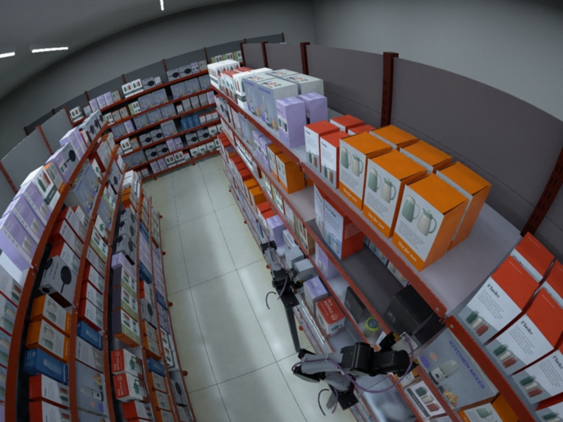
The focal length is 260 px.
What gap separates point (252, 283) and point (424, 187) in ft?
8.02

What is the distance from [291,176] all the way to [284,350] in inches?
64.09

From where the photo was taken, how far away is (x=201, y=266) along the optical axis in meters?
3.01

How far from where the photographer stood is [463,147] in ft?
2.71

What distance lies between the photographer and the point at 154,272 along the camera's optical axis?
2.54 metres

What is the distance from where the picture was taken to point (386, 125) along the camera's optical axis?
1.19 metres

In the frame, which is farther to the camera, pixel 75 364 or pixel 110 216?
pixel 110 216

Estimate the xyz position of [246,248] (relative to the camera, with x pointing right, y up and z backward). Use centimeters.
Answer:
(-44.5, -46.6, -316.3)

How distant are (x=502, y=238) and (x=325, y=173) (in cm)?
73.3

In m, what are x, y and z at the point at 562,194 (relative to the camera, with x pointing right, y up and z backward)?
(0.903, 0.054, -0.456)

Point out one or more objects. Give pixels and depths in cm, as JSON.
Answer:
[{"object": "tall box", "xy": [320, 208], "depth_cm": 118.6}]

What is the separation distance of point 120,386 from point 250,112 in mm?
2009

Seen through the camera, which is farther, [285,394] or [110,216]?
[110,216]

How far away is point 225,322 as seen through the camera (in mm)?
2414

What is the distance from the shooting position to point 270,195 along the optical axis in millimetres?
2066

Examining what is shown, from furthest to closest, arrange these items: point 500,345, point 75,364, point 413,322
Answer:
1. point 75,364
2. point 413,322
3. point 500,345

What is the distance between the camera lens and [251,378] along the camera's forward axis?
1943 mm

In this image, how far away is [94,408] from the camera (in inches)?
30.84
